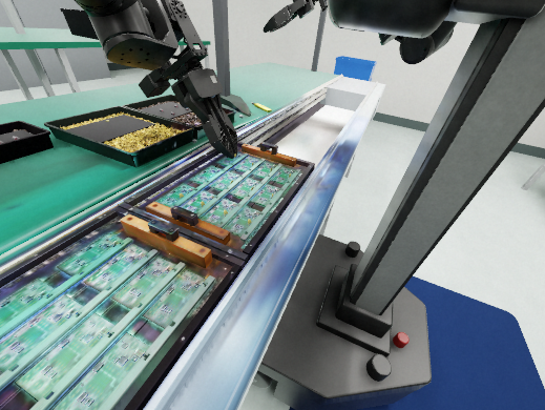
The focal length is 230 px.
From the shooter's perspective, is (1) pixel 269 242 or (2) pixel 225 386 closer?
(2) pixel 225 386

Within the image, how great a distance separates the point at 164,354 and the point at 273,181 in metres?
0.34

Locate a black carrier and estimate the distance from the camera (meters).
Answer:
(228, 242), 0.335 meters

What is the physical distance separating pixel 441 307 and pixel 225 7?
151.7 centimetres

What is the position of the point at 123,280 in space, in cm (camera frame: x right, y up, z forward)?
(-17.2, -8.9, 27.2)

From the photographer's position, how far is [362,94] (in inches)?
52.01

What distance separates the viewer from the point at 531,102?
0.29 meters

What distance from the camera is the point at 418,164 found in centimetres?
43.0

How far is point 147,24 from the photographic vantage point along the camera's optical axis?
0.37 metres

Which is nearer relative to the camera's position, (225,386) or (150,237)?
(225,386)

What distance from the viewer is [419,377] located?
60.5 cm

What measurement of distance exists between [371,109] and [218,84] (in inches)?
31.12

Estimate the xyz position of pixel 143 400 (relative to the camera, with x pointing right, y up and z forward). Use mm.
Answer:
(-103, -157, 182)

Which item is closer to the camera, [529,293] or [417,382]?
[417,382]

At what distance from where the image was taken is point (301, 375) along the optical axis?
59.4 cm

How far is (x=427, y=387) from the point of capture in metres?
0.81

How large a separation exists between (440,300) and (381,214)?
0.68 meters

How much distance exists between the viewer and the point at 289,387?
0.62 metres
